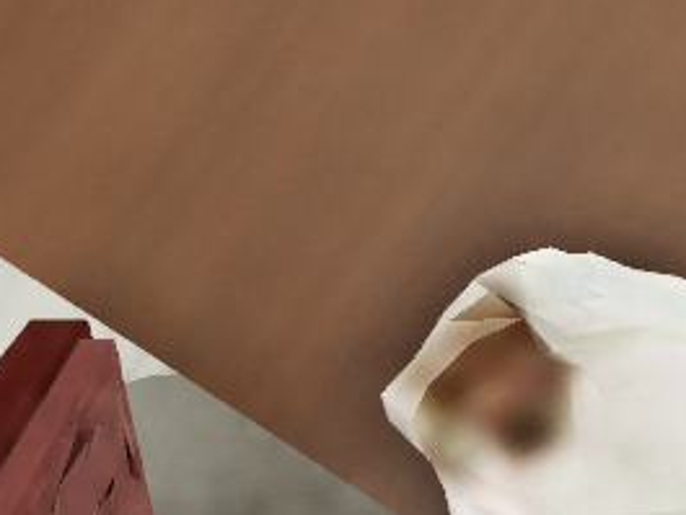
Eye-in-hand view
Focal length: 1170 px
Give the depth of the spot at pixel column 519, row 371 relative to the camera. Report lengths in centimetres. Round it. roughly 7 centimetres
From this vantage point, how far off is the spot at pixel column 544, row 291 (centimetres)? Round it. roughly 8 centimetres
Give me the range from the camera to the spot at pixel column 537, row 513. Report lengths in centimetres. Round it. roughly 7 centimetres
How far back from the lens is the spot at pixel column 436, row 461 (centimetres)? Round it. roughly 7 centimetres
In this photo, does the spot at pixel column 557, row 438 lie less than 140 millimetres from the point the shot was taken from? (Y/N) Y
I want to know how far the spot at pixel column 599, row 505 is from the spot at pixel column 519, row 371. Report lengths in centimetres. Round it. roughly 1 centimetre
